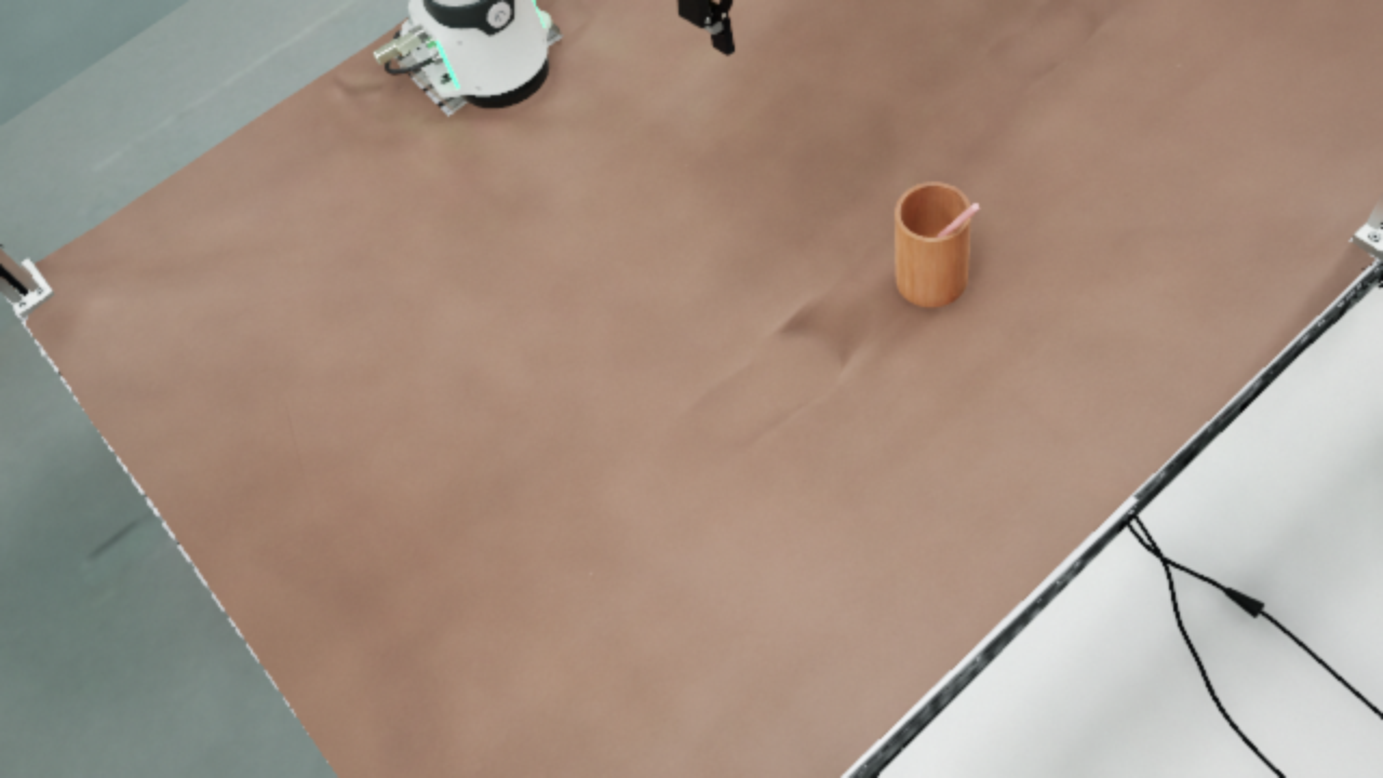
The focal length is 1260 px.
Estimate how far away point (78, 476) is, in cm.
241.8
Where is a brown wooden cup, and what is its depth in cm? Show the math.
Position in the image: (917, 212)
Edges: (932, 181), (932, 306)
Apparent size = 306 - 181 = 125 px
Real size ≈ 14.3 cm
Depth = focal length × real size / apparent size = 1260 × 14.3 / 125 = 144.1 cm
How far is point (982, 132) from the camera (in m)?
1.555
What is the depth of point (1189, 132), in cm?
150.7
